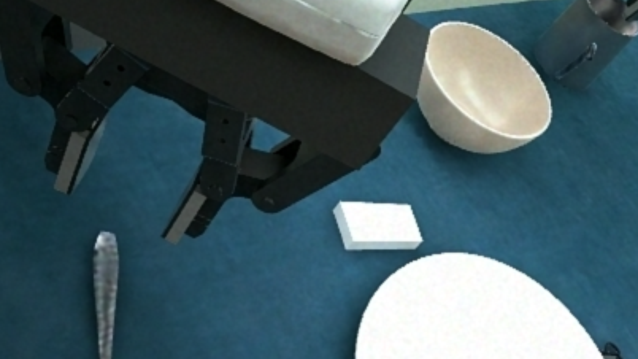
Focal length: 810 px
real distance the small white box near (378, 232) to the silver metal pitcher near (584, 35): 33.3 cm
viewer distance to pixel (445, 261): 54.7 cm
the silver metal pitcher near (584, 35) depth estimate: 74.1 cm
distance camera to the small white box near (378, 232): 54.5 cm
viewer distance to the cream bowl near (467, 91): 68.6 cm
